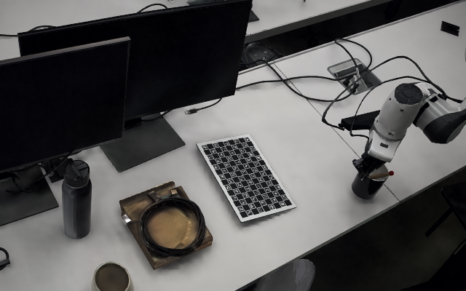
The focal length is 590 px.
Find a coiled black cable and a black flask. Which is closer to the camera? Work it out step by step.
Coiled black cable: pixel (166, 201), depth ~ 158.3 cm
Black flask: pixel (78, 206), depth ~ 140.4 cm
Depths: 140.4 < 158.3
Closer to the camera: black flask
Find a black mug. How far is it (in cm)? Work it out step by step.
Location: (364, 190)
Edge pixels: (351, 184), (380, 188)
Span in pixels = sqrt((380 - 351)**2 + (188 - 184)**2) = 29 px
True span ~ 8.9 cm
Depth = focal length * true span / span in pixels = 590 * 8.9 / 29 = 181.1 cm
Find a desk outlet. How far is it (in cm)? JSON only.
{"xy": [350, 70], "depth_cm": 221.0}
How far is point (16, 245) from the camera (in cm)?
148.6
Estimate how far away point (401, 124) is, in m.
1.484
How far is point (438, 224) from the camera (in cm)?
212.7
